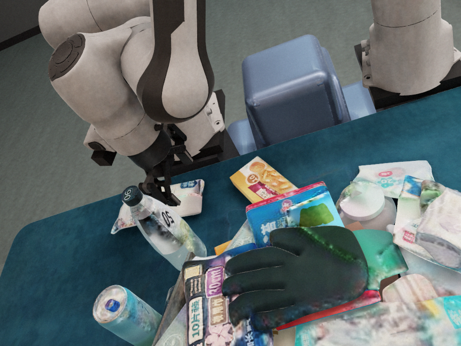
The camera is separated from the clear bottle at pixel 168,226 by 25 inches.
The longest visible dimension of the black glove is 9 inches.
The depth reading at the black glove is 20 inches.
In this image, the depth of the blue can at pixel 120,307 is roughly 22 inches.
